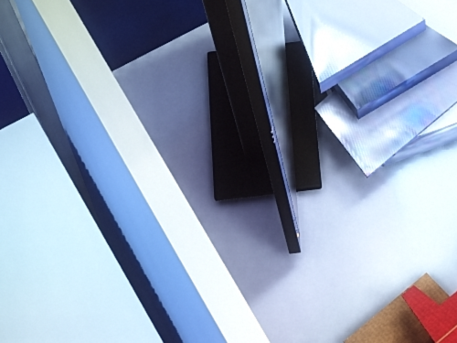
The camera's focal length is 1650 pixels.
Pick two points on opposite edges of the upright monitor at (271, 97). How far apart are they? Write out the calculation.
Real size ≈ 13.0 cm
Opposite edges: (209, 103), (314, 94)
Size in the image = √((314 - 209)² + (103 - 94)²) = 105 px
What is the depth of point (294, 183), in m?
1.95
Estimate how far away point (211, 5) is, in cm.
170.9
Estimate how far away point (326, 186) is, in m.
1.99
